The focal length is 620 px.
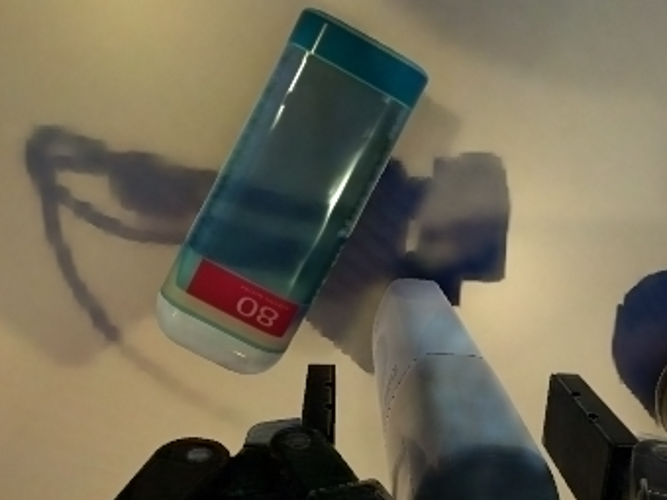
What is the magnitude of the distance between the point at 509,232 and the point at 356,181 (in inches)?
3.30

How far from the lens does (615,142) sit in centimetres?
21.6

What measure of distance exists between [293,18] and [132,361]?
5.41 inches

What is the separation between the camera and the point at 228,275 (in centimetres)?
16.7

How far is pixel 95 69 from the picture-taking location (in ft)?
0.69

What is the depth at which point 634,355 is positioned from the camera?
0.766 ft

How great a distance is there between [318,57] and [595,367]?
0.521ft

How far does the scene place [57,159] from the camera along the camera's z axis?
0.716 feet

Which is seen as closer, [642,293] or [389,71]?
[389,71]

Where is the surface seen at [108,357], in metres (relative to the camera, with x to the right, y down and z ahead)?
(-0.086, 0.041, 0.234)

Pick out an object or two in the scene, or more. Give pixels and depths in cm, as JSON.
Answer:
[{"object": "white deodorant stick", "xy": [418, 324], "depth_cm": 17.7}]

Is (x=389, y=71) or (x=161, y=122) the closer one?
(x=389, y=71)

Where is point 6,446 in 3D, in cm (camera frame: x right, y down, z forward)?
(-13.0, 7.8, 24.3)

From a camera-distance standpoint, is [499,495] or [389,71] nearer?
[499,495]

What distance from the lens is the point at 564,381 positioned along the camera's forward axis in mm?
157

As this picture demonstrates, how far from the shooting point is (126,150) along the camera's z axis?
0.22 metres

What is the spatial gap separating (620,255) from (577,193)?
0.094 feet

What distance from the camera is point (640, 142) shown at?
0.710ft
